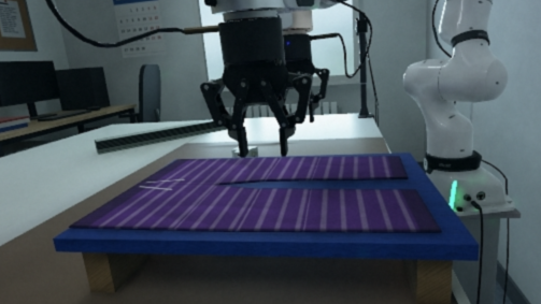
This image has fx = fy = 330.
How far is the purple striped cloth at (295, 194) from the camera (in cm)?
54.3
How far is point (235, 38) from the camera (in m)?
0.367
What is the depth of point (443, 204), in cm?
46.4
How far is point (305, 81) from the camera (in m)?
0.393
